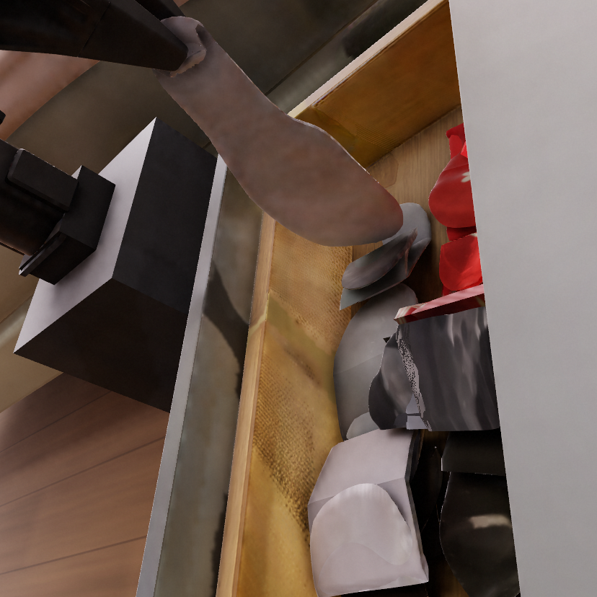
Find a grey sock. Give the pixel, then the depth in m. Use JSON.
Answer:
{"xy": [417, 225], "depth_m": 0.376}

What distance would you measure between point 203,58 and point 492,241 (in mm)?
142

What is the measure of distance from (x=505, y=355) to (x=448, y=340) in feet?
0.38

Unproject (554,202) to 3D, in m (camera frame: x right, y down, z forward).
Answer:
(0.062, -0.023, 0.155)

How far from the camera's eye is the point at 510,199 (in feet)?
0.55

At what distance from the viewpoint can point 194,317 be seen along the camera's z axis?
0.33 metres

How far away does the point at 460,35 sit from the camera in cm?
21.5

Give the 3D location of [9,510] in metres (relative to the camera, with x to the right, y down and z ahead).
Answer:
(-0.670, 0.490, 1.502)

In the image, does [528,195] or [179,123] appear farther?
[179,123]

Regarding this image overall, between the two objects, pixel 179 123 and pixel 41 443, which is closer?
pixel 179 123

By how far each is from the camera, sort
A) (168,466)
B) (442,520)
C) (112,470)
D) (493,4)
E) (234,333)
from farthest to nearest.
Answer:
(112,470), (234,333), (168,466), (442,520), (493,4)

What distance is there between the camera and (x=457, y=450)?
262mm

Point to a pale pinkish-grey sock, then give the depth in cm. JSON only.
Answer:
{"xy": [339, 205], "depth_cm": 32.8}

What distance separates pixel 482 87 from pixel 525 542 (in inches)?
5.20

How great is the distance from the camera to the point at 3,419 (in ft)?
6.00

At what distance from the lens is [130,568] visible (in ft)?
3.32

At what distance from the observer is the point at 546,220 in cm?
15.4

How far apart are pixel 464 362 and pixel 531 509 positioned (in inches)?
5.09

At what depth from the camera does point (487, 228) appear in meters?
0.17
